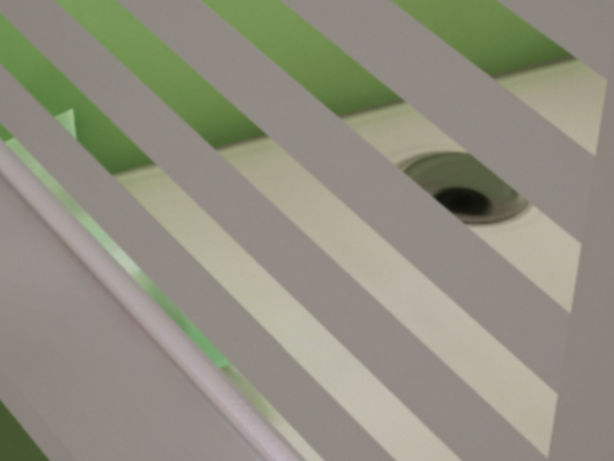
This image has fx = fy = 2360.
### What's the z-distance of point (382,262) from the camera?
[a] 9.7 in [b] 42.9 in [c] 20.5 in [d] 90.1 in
[b] 42.9 in

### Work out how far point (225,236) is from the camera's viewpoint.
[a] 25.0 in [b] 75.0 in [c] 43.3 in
[c] 43.3 in

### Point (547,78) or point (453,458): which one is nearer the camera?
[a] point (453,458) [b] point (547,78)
[a] point (453,458)

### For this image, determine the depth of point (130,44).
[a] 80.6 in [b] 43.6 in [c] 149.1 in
[b] 43.6 in

